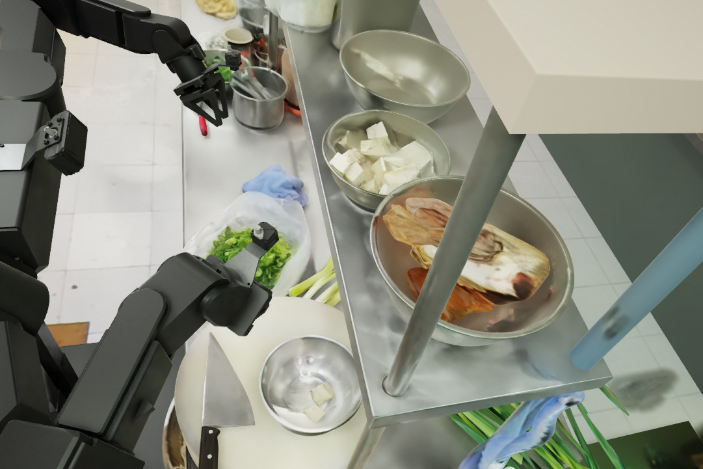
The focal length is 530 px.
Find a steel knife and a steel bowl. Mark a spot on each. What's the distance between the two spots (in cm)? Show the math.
Steel knife: pixel (234, 411), depth ≈ 88.0 cm
Steel bowl: pixel (391, 79), depth ≈ 93.7 cm
Gap across the image ≈ 63.1 cm
Depth gap = 93.7 - 88.0 = 5.7 cm
Total distance = √(gap across the image² + depth gap²) = √(63.1² + 5.7²) = 63.4 cm
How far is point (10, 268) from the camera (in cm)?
64.9
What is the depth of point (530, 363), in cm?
63.0
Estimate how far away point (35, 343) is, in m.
0.62
